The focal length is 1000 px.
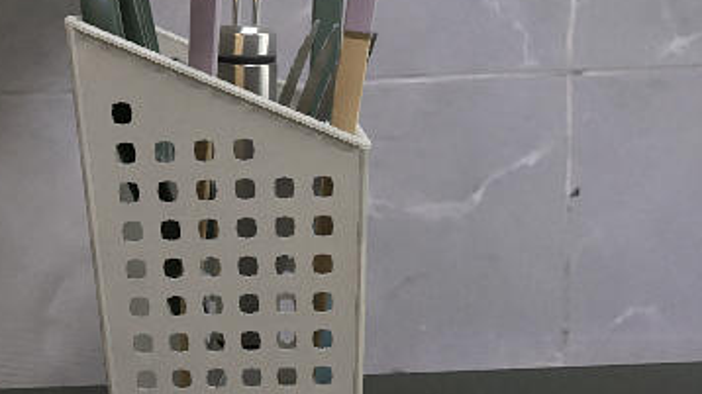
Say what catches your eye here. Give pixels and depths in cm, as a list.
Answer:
- wooden chopstick [357, 51]: 24.4 cm
- perforated utensil holder [104, 71]: 24.4 cm
- green handled kitchen scissors [122, 10]: 27.3 cm

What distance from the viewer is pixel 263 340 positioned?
26.3cm

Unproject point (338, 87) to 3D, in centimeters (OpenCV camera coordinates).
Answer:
(-0.3, -2.7, 24.9)

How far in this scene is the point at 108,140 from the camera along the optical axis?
0.815ft

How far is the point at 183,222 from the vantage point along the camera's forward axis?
0.255 metres

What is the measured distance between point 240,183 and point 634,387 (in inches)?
10.21

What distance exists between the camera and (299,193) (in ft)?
0.836

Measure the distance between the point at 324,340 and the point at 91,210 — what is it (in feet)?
0.312

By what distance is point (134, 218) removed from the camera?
0.832ft

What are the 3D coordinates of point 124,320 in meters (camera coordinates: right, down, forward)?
(-0.060, 0.033, 0.260)

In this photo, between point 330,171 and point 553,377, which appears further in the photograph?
point 553,377

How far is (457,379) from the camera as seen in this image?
1.549ft

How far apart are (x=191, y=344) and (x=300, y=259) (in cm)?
3.7

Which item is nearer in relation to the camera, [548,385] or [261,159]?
[261,159]

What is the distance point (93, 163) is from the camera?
9.82 inches

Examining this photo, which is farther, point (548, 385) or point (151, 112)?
point (548, 385)

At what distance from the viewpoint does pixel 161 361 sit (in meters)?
0.263

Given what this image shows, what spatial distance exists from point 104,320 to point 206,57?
74 mm
